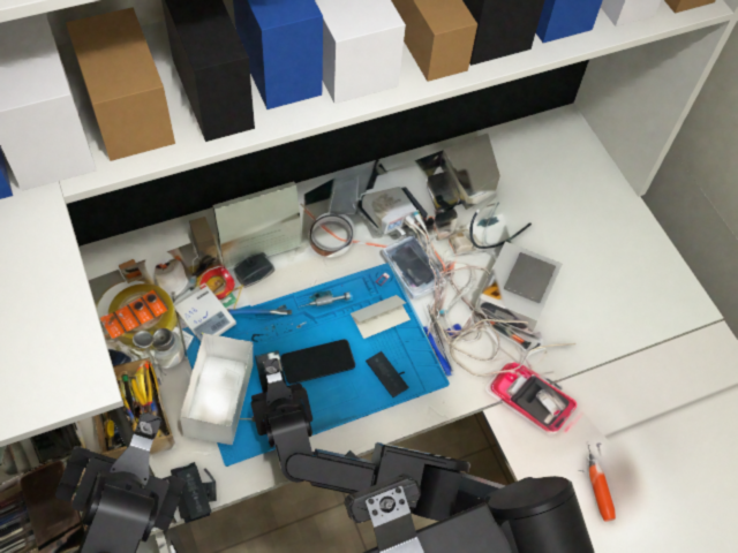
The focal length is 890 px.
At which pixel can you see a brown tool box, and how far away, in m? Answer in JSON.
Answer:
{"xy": [130, 370], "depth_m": 1.675}

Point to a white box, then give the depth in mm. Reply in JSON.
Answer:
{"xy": [217, 411], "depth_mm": 1670}

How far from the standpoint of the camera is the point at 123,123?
1.249 m

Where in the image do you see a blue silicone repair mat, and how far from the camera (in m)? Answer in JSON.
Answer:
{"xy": [339, 403], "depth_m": 1.699}

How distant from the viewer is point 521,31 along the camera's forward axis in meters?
1.418

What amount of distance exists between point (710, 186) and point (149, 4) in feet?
4.168

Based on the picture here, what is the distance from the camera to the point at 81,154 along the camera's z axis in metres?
1.252

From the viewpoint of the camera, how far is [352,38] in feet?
4.191

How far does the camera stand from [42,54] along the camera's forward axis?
1186 millimetres

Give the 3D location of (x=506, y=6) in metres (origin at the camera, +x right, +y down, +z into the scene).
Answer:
(0.210, -0.412, 1.354)

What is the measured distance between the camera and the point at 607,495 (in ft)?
5.278

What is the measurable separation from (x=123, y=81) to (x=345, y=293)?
719 mm

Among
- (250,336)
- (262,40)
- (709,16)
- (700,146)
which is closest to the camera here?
(262,40)

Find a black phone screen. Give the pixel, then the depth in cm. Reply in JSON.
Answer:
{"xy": [329, 351], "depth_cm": 174.5}

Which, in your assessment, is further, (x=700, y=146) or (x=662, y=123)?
(x=700, y=146)

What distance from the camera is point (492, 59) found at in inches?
56.98

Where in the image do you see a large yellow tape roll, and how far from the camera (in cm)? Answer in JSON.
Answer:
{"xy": [136, 293], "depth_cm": 175.6}

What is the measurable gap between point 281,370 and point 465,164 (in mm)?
615

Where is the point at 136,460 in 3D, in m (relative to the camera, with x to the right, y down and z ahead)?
(-0.285, 0.226, 1.091)

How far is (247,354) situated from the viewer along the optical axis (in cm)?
169.6

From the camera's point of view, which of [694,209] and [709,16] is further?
[694,209]

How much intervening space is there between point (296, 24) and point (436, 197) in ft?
2.443
